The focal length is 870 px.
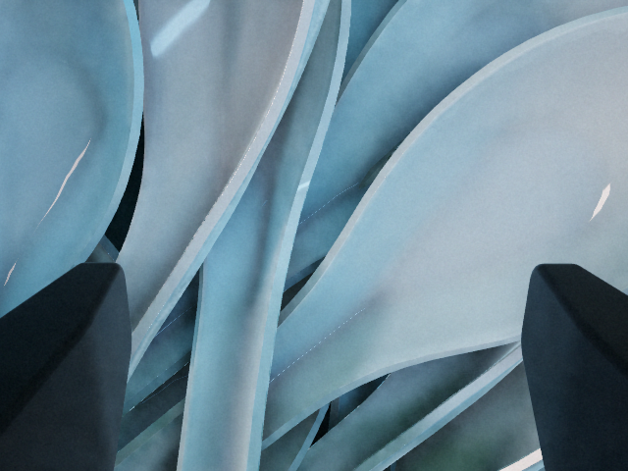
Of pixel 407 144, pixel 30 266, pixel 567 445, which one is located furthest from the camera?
pixel 30 266

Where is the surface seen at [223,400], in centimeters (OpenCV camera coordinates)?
(-1.4, 2.5, 13.1)

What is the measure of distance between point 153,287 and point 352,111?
0.150ft

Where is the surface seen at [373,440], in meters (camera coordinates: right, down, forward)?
(0.010, 0.035, 0.151)

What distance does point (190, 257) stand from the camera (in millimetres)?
127

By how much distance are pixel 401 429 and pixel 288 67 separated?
69 mm

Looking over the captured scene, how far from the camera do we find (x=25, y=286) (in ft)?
0.497

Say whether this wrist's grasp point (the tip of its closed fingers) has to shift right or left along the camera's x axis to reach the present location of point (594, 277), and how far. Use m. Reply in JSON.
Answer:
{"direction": "right", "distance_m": 0.025}

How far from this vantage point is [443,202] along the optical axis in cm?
14.2

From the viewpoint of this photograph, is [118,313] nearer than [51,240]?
Yes

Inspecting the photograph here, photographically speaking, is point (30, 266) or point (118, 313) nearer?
point (118, 313)

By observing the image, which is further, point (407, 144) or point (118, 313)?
point (407, 144)

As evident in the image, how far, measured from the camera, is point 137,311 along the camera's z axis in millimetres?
134

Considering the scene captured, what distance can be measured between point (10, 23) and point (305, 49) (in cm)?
5.1

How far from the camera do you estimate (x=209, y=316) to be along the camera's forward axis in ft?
0.442

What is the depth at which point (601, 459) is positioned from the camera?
0.068 meters

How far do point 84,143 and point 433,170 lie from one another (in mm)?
58

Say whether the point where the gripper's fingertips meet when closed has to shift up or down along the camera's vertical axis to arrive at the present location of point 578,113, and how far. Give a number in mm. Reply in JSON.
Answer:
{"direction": "up", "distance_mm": 26}

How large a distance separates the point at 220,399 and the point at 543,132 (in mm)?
65

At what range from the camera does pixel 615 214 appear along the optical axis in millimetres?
134

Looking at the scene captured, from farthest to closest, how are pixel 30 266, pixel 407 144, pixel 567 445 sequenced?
pixel 30 266, pixel 407 144, pixel 567 445

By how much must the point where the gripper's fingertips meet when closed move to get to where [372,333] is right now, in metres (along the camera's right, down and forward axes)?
(0.008, 0.009, 0.055)

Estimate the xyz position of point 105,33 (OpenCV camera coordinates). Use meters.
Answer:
(-0.031, -0.030, 0.130)

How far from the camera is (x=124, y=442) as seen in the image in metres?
0.153

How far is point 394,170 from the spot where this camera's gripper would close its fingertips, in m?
0.050

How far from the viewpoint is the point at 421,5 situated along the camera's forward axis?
144mm

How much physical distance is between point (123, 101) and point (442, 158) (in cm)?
5.0
